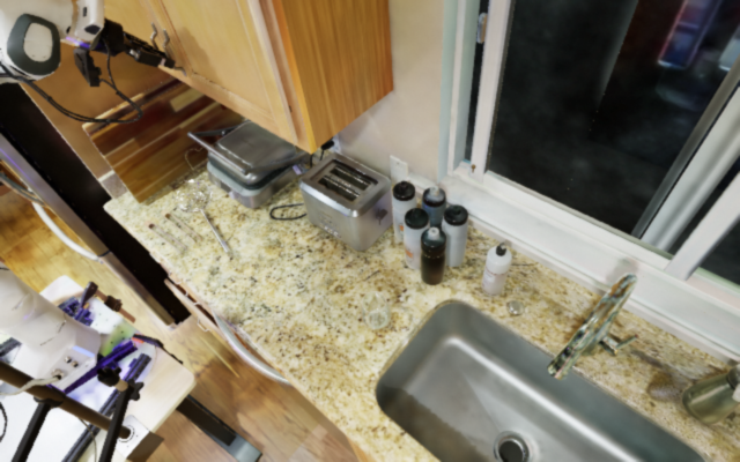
Q1. I want to know how far the refrigerator door located at (35, 181) is from the camera. Tell me briefly.
A1. Roughly 4.8 ft from the viewpoint.

Q2. What is the distance between the camera and the black squeeze bottle located at (435, 243)? Tell me briefly.
A2. Estimated at 3.8 ft.

Q3. Camera distance of the silver toaster located at (341, 183)? Tell me briefly.
A3. 4.4 ft.

Q4. Give an estimate of the distance between the black squeeze bottle located at (435, 243) and the refrigerator door located at (35, 181). Tell me briefly.
A4. Around 4.4 ft, point to point.

Q5. What is the distance between the metallic container located at (700, 397) and pixel (577, 245), measured point to point? Tell me briefly.
A5. That's roughly 1.4 ft.

Q6. Distance of pixel (226, 374) from camera < 10 ft?
A6. yes

Q7. How much is the distance from the cabinet door located at (227, 46) to the silver toaster located at (341, 183)? Tell me briefly.
A7. My estimate is 1.7 ft.

Q8. How far back from the lens is pixel (406, 132)? Tell me briefly.
A8. Roughly 4.0 ft from the viewpoint.

